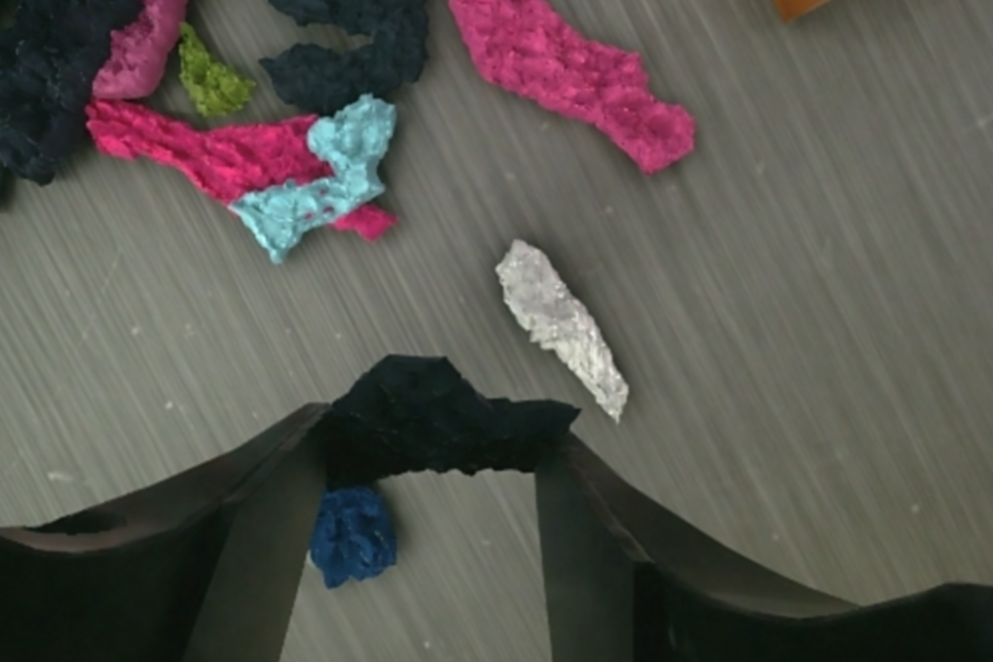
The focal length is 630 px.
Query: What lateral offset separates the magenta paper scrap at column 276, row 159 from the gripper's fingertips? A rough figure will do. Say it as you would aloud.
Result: Seven centimetres left.
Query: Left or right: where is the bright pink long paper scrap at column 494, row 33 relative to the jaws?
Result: Right.
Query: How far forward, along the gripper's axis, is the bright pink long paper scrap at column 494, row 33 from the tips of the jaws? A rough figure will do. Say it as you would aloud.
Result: Sixteen centimetres.
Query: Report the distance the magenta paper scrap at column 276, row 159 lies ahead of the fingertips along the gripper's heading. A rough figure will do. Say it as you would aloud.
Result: Twelve centimetres.
